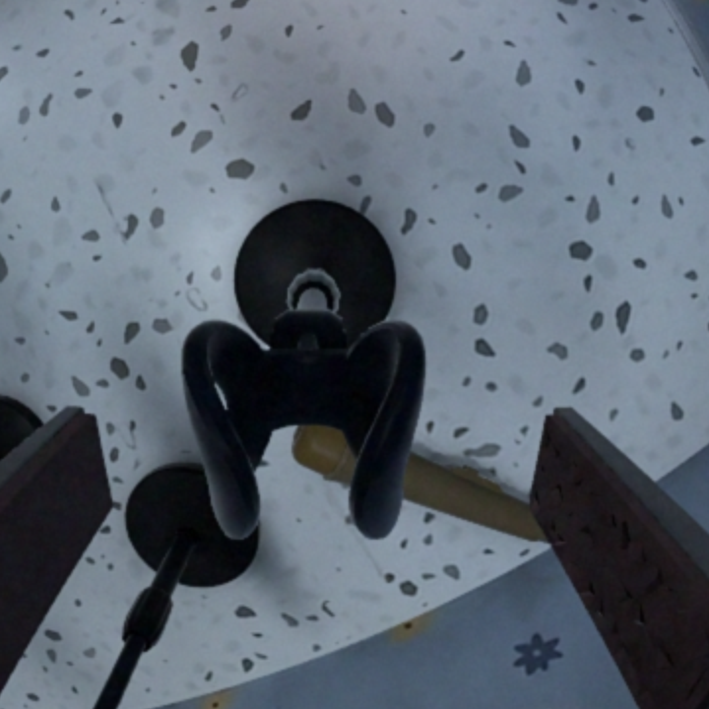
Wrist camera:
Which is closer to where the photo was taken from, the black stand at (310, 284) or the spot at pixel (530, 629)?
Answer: The black stand at (310, 284) is nearer.
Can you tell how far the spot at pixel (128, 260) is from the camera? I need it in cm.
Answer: Roughly 36.2 centimeters.
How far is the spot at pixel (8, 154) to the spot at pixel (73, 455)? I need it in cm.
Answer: About 39.8 centimeters.
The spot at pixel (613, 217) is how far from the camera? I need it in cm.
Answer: About 37.0 centimeters from the camera.
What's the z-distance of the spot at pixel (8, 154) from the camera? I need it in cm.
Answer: Looks like 34.0 centimeters.
